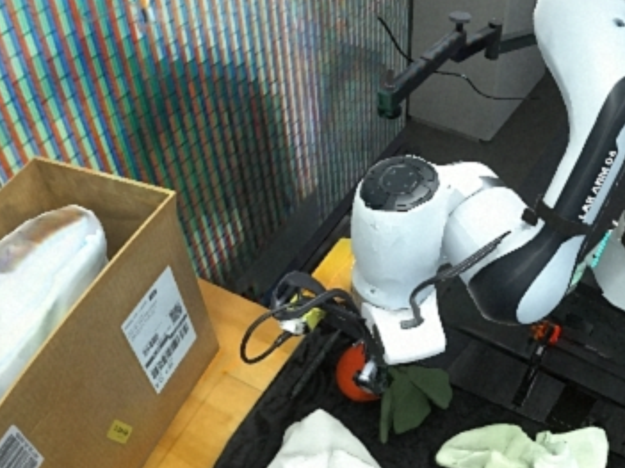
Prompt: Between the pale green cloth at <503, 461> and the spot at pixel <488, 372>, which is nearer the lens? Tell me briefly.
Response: Going with the pale green cloth at <503, 461>.

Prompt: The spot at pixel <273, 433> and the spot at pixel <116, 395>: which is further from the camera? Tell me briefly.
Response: The spot at pixel <273, 433>.

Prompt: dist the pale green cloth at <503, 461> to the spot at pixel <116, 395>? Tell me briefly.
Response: roughly 48.9 centimetres

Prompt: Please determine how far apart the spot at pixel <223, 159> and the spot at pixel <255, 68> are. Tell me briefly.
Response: About 25.3 centimetres apart.

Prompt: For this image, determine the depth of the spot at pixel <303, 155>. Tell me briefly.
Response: Looks like 185.2 centimetres.

